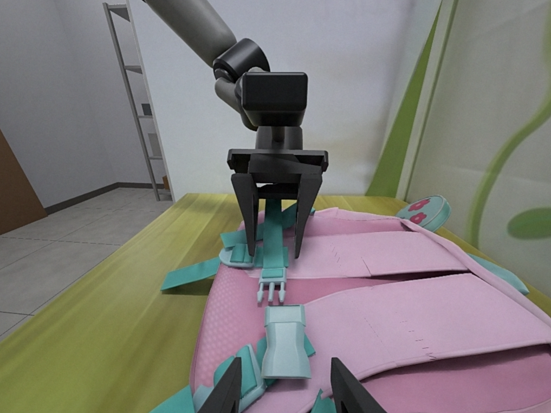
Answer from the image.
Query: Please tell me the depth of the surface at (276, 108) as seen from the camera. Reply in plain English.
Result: It's about 12.1 cm away.
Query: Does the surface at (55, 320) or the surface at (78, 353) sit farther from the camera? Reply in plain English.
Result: The surface at (55, 320), it's more distant.
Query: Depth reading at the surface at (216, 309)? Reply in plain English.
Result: It's 16.0 cm away.
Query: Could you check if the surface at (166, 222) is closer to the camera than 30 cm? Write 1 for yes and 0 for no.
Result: 0
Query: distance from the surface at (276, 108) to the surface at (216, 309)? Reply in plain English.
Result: 16.0 cm or so.
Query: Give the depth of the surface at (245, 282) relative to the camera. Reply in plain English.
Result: I'd say 18.7 cm.
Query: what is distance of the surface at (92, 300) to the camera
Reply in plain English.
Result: About 22.0 cm.
